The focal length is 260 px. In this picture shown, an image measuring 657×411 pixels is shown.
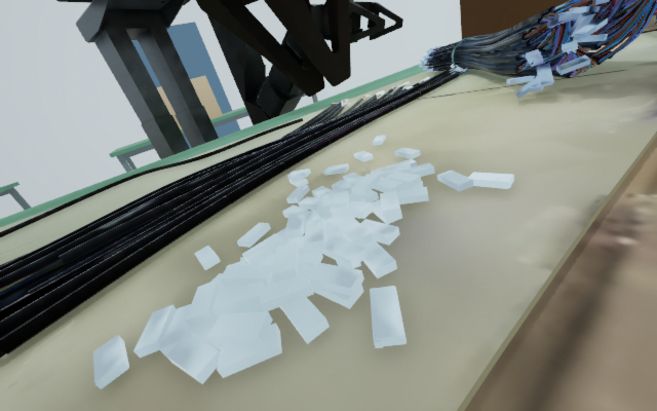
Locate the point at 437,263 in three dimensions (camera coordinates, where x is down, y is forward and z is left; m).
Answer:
(0.015, 0.070, -0.029)

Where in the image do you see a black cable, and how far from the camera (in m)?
(125,179), 0.364 m

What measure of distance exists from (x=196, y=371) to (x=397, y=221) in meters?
0.071

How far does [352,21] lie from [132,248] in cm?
53.1

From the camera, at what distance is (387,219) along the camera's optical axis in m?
0.091

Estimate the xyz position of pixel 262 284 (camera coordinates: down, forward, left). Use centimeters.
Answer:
(2.2, 7.3, 1.8)

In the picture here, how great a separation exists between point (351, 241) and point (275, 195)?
82mm

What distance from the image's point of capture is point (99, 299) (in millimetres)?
104

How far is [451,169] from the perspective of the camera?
0.387 ft

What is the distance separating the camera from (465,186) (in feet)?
0.318

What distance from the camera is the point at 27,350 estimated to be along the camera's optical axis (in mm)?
88

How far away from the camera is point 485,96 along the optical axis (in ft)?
0.723

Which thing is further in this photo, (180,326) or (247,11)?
(247,11)

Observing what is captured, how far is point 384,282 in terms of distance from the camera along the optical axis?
0.070 meters

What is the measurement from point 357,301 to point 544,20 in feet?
0.763

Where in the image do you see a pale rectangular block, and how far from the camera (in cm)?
(362, 213), 9.3 cm

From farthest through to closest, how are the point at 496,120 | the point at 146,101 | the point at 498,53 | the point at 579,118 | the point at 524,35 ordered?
the point at 146,101 → the point at 498,53 → the point at 524,35 → the point at 496,120 → the point at 579,118

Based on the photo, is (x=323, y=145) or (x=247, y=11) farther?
(x=323, y=145)

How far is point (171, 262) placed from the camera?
0.114 metres
